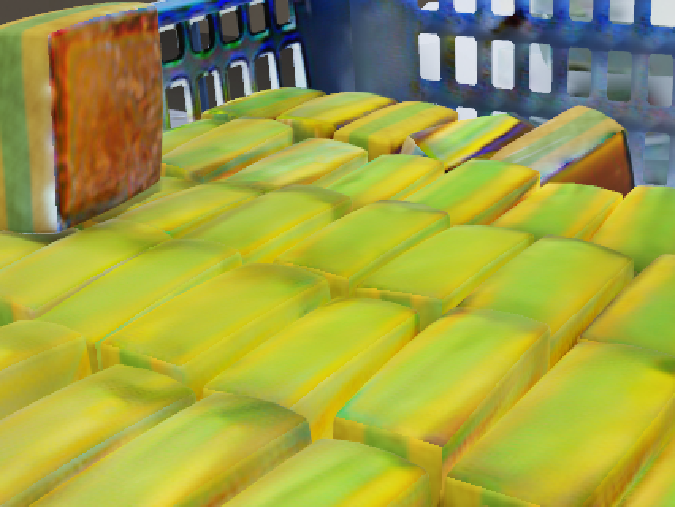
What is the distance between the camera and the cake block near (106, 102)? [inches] The cake block near (106, 102) appears at a camera distance of 15.7 inches.
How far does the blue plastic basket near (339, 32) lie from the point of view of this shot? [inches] Looking through the camera, the blue plastic basket near (339, 32) is about 25.8 inches away.
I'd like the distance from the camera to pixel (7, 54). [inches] Seen from the camera, pixel (7, 54) lies at a depth of 14.5 inches.
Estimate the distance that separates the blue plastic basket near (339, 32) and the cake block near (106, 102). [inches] The cake block near (106, 102) lies at a distance from the blue plastic basket near (339, 32) of about 11.2 inches.
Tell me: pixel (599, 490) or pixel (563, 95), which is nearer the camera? Between pixel (599, 490) and pixel (563, 95), the lens is nearest to pixel (599, 490).
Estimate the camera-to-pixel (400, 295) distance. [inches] The distance between the lens and pixel (400, 295) is 13.1 inches.
